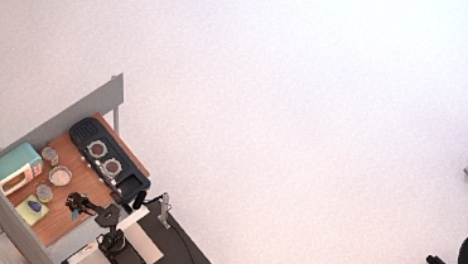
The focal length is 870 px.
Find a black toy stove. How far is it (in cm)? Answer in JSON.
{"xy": [116, 176], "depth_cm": 397.1}
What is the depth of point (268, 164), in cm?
488.3
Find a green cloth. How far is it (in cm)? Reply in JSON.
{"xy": [29, 216], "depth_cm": 388.4}
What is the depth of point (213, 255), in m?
4.657
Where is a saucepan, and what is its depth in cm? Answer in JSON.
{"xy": [58, 174], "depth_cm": 397.8}
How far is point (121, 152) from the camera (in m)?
4.011
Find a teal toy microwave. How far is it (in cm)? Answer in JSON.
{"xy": [15, 171], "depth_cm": 379.9}
